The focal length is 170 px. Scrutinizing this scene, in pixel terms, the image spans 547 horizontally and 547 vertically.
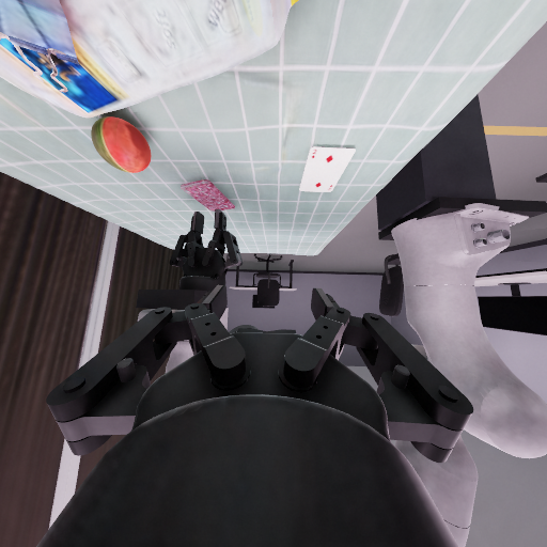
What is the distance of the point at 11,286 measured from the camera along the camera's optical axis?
1.227 ft

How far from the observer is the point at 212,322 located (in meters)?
0.085

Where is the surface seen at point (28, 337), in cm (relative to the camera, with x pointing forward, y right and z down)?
(41.2, -59.4, 15.4)

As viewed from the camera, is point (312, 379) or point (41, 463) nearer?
point (312, 379)

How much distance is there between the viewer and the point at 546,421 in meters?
0.218

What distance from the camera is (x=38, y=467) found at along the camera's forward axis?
1.506ft

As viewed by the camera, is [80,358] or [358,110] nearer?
[358,110]

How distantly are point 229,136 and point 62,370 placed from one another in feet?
2.571

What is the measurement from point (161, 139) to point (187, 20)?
0.152 m

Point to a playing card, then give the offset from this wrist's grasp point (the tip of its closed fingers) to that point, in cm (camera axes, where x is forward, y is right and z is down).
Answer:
(327, 176), offset (9.9, 8.5, -16.6)

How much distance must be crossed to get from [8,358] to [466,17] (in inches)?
33.23

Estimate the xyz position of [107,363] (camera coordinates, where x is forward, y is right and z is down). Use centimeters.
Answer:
(6.5, -6.4, 3.5)

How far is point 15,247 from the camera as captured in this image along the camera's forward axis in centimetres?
37.7

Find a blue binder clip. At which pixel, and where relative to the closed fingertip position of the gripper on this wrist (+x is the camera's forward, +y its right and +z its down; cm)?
(21, 25), offset (-8.0, -11.1, -13.3)

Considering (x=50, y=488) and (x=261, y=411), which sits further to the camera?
(x=50, y=488)

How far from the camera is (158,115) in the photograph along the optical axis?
0.179 meters

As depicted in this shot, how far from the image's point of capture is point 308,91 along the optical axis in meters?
0.157

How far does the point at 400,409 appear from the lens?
0.197ft

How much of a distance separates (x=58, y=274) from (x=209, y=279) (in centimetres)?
52.9
